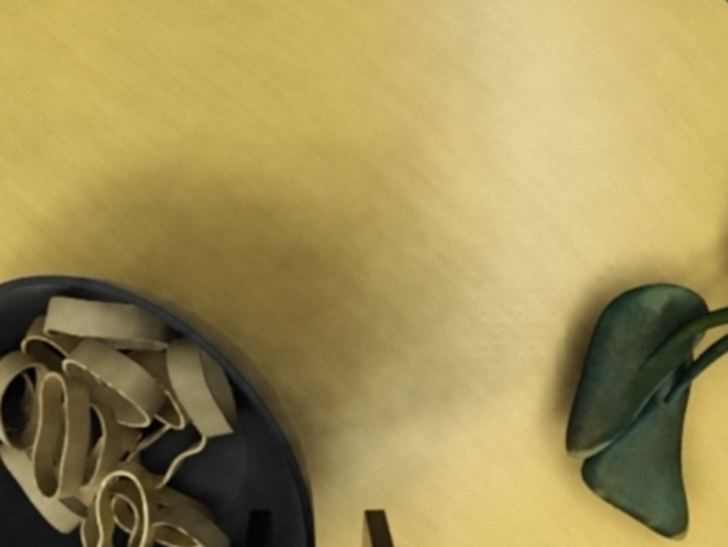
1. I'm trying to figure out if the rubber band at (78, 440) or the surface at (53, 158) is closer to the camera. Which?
the rubber band at (78, 440)
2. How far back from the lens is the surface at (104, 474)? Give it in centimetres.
19.1 centimetres
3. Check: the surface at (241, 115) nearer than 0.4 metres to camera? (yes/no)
yes
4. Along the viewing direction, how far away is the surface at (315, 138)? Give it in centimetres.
20.8 centimetres
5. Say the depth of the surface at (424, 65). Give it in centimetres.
20.2 centimetres
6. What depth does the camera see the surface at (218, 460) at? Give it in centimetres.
22.2 centimetres
